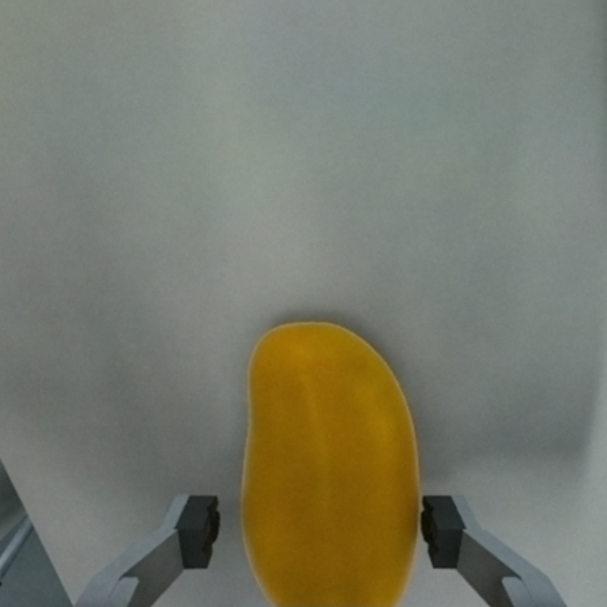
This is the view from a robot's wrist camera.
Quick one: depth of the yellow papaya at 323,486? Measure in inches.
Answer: 3.9 inches, roughly.
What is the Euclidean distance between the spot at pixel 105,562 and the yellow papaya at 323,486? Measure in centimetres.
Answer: 13.6 centimetres
